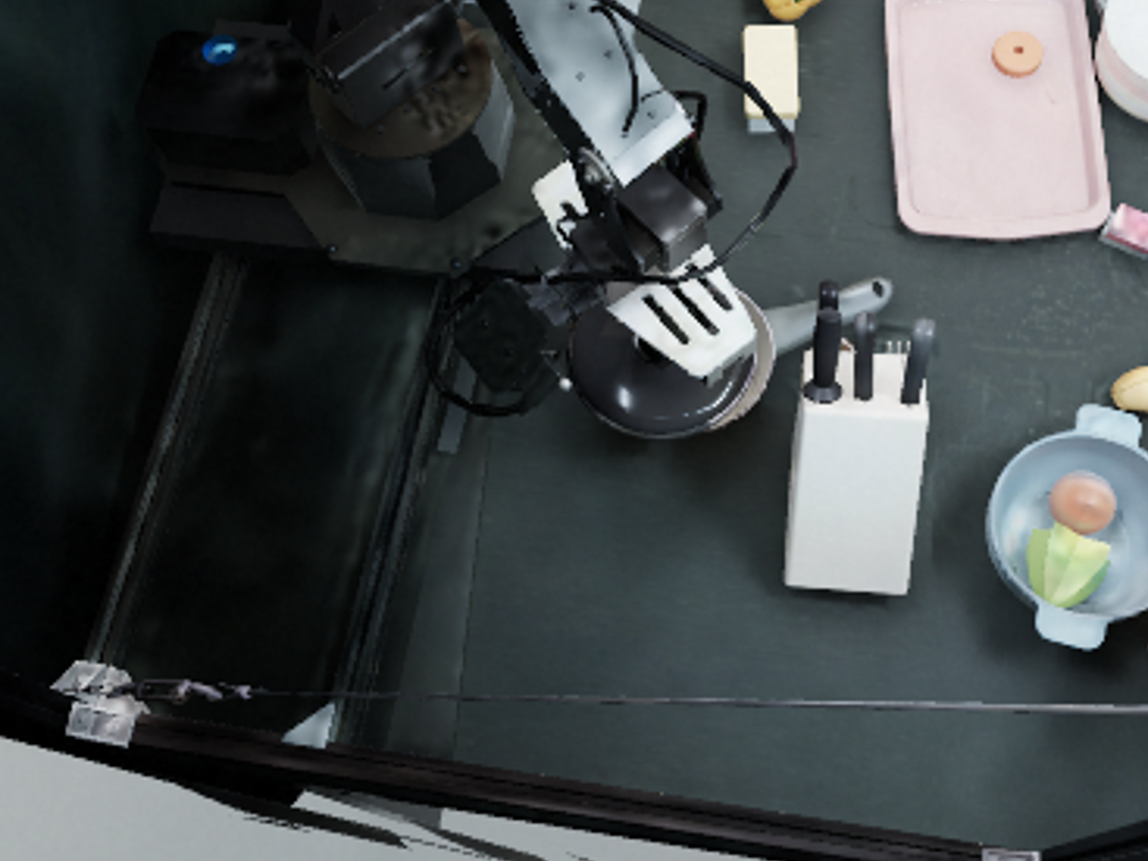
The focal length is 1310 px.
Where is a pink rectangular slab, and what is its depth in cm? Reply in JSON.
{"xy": [977, 139], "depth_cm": 96.0}
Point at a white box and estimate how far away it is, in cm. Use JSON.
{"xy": [833, 455], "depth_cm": 76.4}
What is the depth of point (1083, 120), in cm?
95.6
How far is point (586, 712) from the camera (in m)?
0.830
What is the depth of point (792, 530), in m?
0.801
